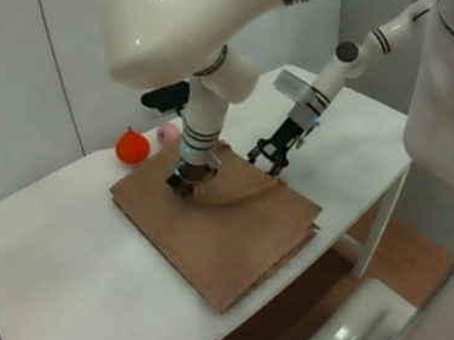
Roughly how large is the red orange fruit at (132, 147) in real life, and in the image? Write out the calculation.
Actual size ≈ 8.1 cm
Edge pixels: (122, 162), (142, 135)
Apparent size = √((142 - 122)² + (162 - 135)²) = 34 px
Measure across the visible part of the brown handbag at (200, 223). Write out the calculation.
Actual size ≈ 25.5 cm
Edge pixels: (165, 258), (258, 168)
Apparent size = √((258 - 165)² + (258 - 168)²) = 129 px
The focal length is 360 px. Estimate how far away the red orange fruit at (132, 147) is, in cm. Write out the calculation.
Depth = focal length × actual size / apparent size = 360 × 8.1 / 34 = 85.8 cm
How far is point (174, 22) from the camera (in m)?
0.200
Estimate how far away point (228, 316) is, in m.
0.557
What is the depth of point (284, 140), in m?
0.718
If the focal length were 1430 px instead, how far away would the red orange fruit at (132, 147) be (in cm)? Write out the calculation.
Depth = focal length × actual size / apparent size = 1430 × 8.1 / 34 = 340.7 cm
